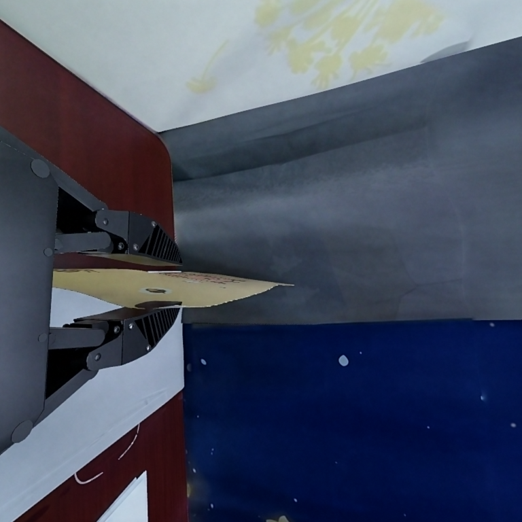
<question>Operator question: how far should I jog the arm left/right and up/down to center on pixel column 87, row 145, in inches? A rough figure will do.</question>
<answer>Left by 7in / up by 7in.</answer>
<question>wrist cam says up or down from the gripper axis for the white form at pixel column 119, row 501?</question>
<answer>Down.</answer>
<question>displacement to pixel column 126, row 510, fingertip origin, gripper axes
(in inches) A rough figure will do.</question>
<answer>Left by 6in / down by 13in / forward by 7in.</answer>
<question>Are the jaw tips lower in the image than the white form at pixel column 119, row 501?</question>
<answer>No.</answer>
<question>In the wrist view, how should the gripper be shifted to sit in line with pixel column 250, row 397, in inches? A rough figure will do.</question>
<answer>Right by 0in / down by 9in.</answer>
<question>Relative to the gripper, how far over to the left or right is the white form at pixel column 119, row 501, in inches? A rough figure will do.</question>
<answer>Left by 6in.</answer>
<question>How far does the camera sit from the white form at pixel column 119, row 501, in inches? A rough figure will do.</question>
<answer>~13in.</answer>
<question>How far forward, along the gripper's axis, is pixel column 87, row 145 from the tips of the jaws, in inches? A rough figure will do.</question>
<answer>~4in.</answer>
